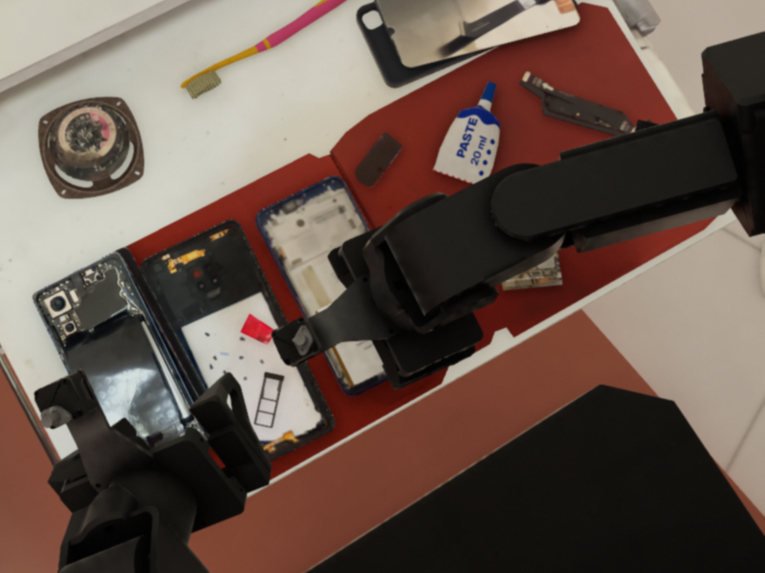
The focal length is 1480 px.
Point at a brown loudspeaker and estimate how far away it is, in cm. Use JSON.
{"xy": [100, 132], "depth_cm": 112.7}
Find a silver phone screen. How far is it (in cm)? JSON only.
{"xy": [474, 2], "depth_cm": 118.4}
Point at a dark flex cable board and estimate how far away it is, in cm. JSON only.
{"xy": [614, 122], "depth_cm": 117.7}
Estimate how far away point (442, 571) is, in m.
1.655
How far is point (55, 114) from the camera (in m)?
1.158
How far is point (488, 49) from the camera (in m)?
1.185
